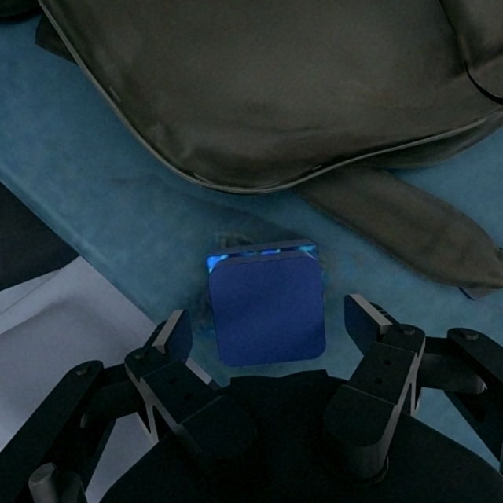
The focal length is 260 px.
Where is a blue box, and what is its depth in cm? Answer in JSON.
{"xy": [242, 284], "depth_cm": 13.8}
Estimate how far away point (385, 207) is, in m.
0.17
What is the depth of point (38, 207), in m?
0.17
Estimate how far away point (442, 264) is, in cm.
17.3
